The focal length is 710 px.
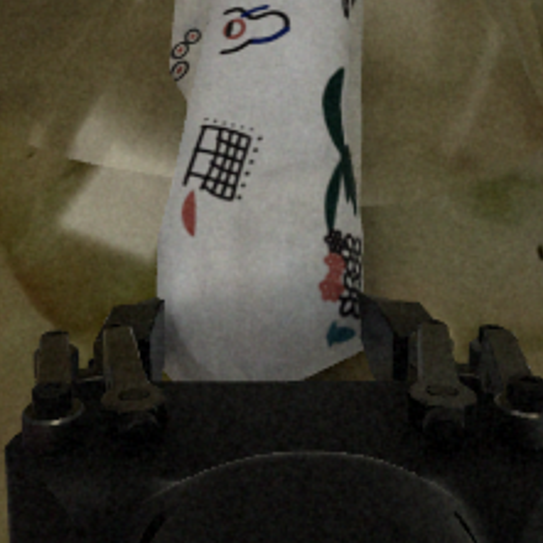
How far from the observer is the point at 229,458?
0.12m

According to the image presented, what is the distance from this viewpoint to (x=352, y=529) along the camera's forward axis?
7.8 cm

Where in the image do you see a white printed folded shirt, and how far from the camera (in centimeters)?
(286, 87), 24.3 centimeters

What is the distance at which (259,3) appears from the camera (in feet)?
0.87

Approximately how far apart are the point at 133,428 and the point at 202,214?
0.11 meters

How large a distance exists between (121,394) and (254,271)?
8.8 centimetres

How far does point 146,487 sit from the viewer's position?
0.11m

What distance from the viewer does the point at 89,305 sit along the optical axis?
29.0cm

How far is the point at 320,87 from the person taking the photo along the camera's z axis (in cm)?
24.2

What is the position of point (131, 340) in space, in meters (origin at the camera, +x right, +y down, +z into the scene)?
(-0.029, 0.014, 0.147)

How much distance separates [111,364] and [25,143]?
0.754 feet

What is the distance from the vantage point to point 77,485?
0.11m

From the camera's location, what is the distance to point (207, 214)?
219mm

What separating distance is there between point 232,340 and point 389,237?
0.12 m

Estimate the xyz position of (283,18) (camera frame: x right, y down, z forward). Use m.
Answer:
(0.004, -0.096, 0.259)
